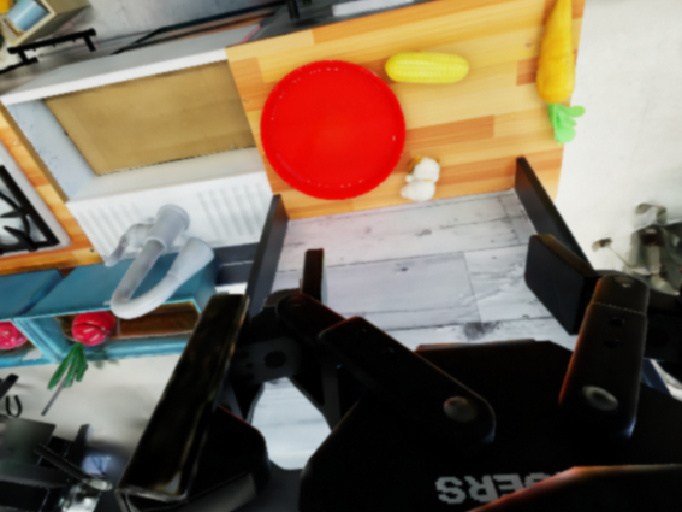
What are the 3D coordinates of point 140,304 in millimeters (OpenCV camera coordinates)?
(-218, 52, 444)

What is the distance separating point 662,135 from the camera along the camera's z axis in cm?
110.5

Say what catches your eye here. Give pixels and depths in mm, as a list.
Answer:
- grey tap (122, 309): 449 mm
- yellow corn (432, 74): 455 mm
- red plate (333, 146): 542 mm
- white plush animal (417, 192): 545 mm
- carrot (552, 88): 455 mm
- red radish (88, 334): 561 mm

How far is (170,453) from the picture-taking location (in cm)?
7.2

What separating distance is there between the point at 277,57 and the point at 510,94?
11.11 inches

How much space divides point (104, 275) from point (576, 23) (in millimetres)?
681

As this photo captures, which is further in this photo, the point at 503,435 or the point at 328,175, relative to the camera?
the point at 328,175

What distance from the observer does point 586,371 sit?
81mm

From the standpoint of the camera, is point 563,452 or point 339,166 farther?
point 339,166

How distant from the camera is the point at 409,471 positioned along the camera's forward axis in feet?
0.233

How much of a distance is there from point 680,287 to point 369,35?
0.438m

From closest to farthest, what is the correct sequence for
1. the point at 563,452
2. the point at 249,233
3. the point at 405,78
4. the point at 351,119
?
the point at 563,452 → the point at 405,78 → the point at 351,119 → the point at 249,233

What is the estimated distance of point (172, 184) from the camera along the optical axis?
60.1cm

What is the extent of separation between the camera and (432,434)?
0.074m

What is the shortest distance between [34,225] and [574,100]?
47.33 inches

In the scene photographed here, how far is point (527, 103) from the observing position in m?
0.503

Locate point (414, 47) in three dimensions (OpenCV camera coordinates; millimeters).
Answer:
(83, -237, 469)

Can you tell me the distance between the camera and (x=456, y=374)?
92mm
